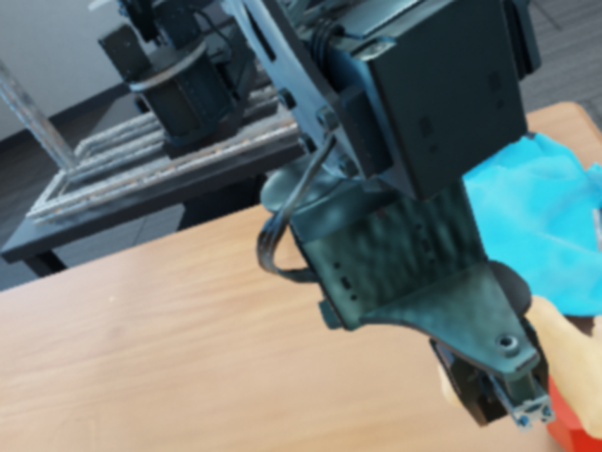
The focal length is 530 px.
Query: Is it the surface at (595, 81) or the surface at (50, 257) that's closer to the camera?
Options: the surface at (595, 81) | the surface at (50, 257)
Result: the surface at (50, 257)
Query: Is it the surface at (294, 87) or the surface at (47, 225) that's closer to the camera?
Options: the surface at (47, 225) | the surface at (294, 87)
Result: the surface at (294, 87)
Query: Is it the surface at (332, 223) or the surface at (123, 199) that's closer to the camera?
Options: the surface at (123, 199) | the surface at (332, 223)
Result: the surface at (332, 223)
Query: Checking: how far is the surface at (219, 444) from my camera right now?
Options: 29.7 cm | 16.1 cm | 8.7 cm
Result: 29.7 cm
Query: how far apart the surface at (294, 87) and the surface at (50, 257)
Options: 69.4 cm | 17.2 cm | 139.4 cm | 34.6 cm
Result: 69.4 cm
